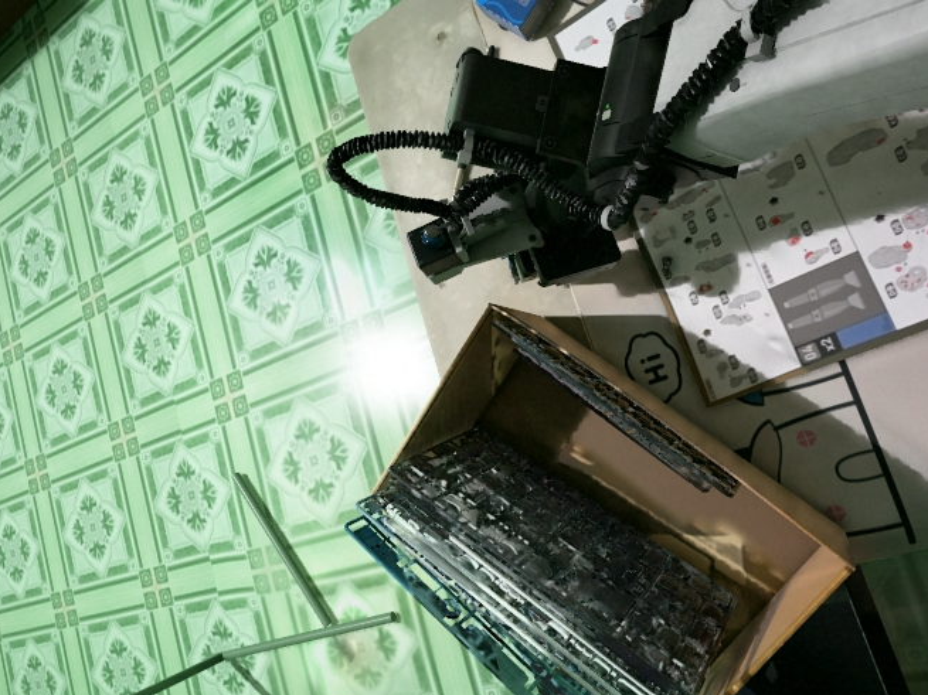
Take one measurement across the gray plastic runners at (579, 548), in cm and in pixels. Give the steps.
Physical size ≈ 26.2 cm
Edges: (439, 443), (715, 650)
Apparent size = √((715 - 439)² + (650 - 443)²) = 345 px
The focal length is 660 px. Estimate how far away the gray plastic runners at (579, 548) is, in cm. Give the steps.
Depth = focal length × physical size / apparent size = 660 × 26.2 / 345 = 50.1 cm
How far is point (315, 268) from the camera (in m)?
1.079
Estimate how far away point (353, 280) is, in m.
1.043
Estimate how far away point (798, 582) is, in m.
0.478
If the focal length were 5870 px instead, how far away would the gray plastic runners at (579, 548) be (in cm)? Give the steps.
Depth = focal length × physical size / apparent size = 5870 × 26.2 / 345 = 445.8 cm
